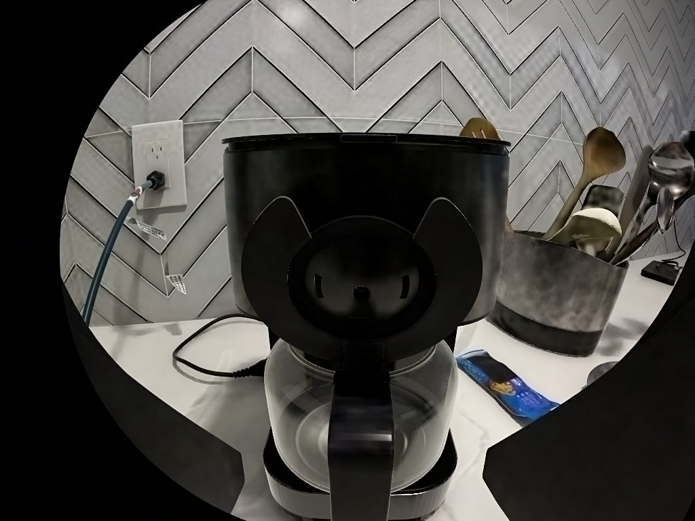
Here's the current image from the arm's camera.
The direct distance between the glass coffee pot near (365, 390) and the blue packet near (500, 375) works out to 0.273 m.
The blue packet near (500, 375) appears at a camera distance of 0.361 m.
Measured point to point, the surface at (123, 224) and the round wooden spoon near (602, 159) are 0.721 m apart.
